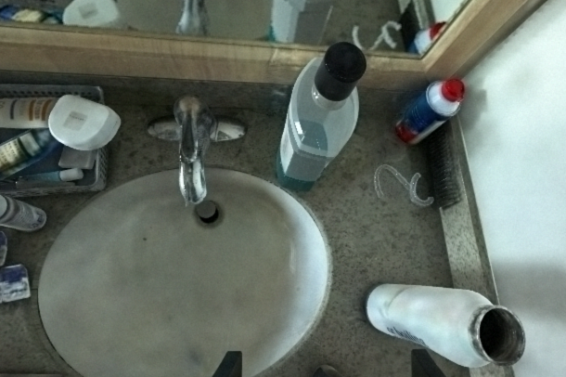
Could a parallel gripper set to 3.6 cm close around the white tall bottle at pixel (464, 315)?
nope

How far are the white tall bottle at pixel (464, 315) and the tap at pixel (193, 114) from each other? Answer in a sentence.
They're about 40 cm apart.

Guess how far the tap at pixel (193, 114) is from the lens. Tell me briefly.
Maybe 41 cm.

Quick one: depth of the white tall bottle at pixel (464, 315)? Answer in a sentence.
The camera is 29 cm from the white tall bottle at pixel (464, 315).

